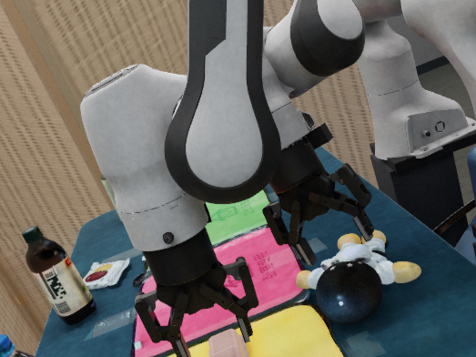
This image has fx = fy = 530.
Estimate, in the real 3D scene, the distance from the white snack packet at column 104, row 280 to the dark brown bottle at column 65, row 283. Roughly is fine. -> That's roughly 0.14 m.
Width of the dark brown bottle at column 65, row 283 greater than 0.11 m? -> no
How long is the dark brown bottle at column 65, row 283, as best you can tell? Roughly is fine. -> Around 0.17 m long.
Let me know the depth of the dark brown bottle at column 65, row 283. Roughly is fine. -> Approximately 0.94 m.
